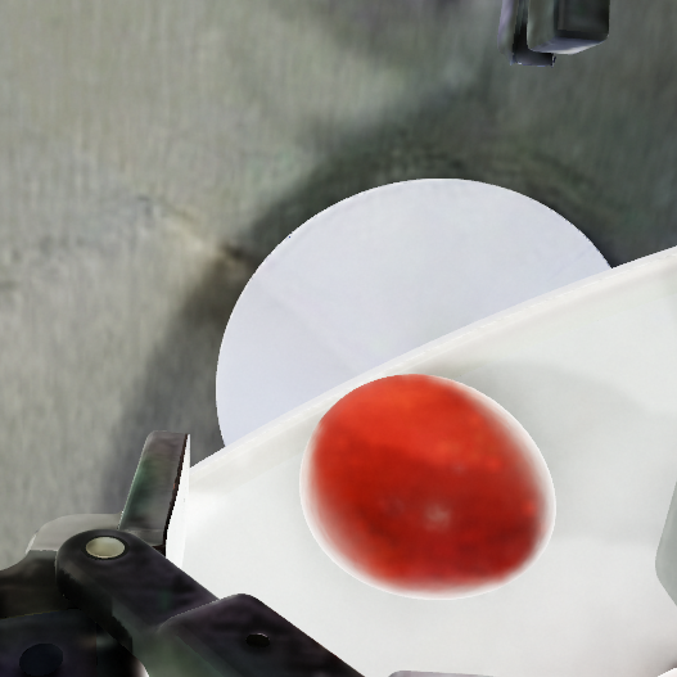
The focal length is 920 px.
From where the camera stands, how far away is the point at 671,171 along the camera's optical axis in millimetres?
1274

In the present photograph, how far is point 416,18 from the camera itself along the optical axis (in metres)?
1.193

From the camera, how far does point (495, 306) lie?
1.300 m

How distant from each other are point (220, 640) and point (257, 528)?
0.373ft

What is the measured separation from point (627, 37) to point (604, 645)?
1136mm

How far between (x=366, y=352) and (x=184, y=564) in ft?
3.627

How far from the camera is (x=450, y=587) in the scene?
6.33 inches

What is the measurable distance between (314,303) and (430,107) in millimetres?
296

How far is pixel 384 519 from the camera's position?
0.156m

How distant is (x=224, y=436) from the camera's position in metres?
1.332

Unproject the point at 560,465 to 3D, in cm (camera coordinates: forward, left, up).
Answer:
(20.3, -4.8, -2.8)

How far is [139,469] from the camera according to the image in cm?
13.9

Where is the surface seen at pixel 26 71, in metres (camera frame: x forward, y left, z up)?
(1.175, 0.394, 0.334)

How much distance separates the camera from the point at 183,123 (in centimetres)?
120.8
